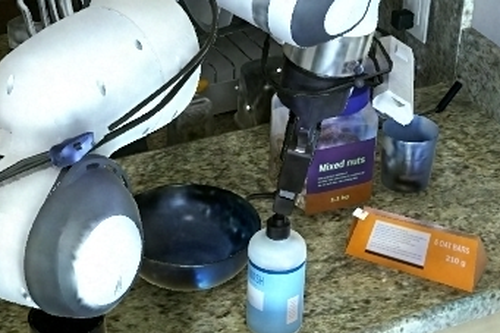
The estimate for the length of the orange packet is 0.18 m.
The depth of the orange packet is 1.67 m.
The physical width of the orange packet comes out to 0.07 m.
